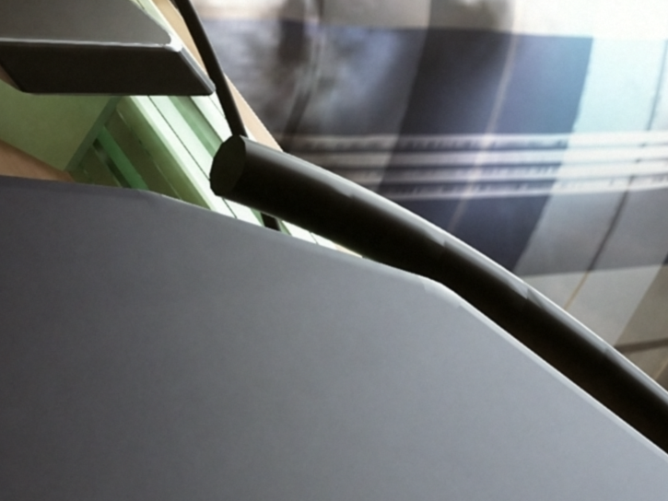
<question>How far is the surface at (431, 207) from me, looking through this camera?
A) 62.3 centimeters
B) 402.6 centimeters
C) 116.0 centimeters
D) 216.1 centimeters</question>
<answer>C) 116.0 centimeters</answer>
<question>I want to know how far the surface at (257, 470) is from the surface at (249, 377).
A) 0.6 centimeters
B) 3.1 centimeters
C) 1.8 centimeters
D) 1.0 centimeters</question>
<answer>B) 3.1 centimeters</answer>
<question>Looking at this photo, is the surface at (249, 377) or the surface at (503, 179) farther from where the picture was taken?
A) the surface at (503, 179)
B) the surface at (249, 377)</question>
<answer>A) the surface at (503, 179)</answer>
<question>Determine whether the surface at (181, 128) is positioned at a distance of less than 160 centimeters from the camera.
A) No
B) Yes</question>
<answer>B) Yes</answer>
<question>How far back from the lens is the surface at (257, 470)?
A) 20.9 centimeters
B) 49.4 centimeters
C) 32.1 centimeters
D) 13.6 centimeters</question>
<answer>B) 49.4 centimeters</answer>
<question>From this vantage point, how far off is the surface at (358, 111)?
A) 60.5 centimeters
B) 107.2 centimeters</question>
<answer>B) 107.2 centimeters</answer>
